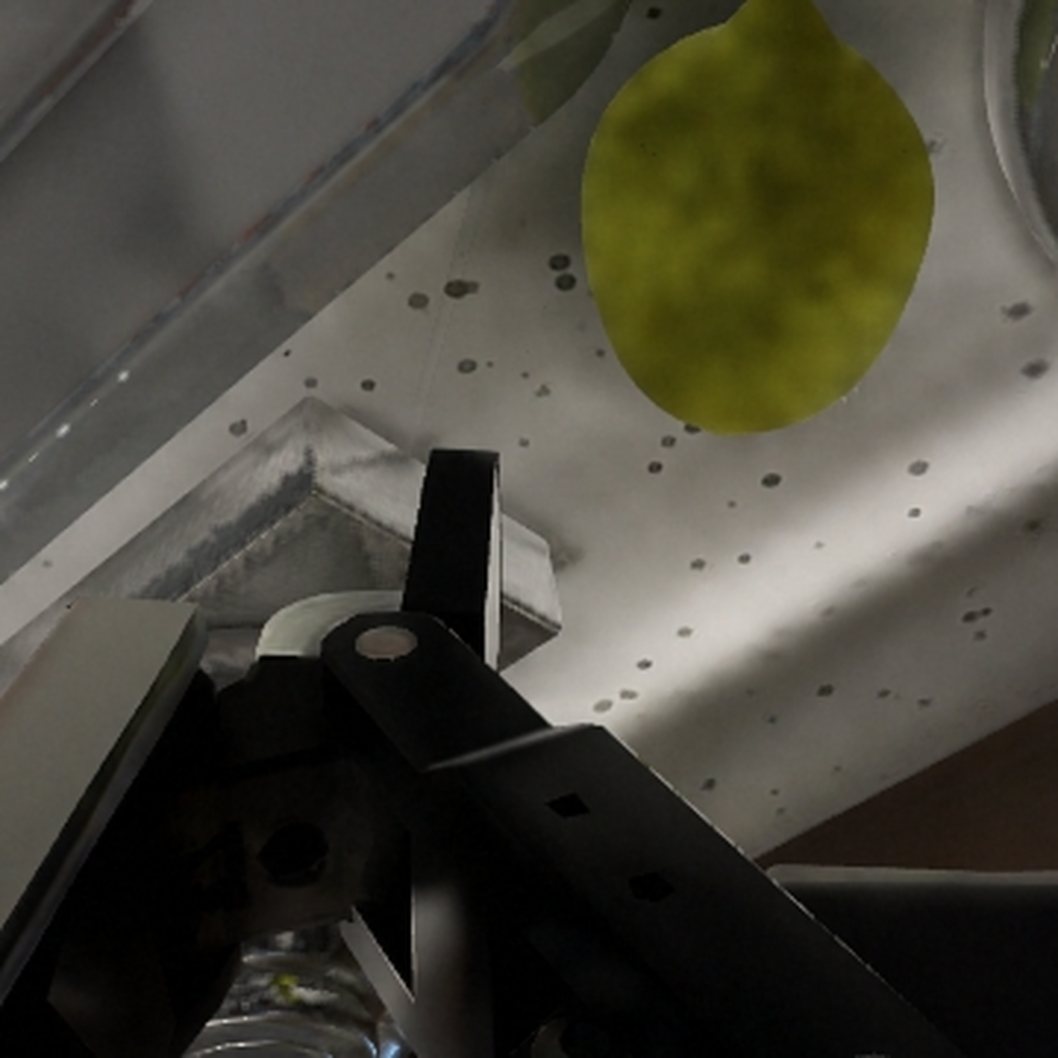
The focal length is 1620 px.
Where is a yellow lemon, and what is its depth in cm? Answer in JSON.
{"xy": [765, 318], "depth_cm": 17.1}
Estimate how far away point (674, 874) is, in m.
0.090
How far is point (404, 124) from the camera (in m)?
0.191
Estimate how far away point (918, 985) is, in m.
0.091
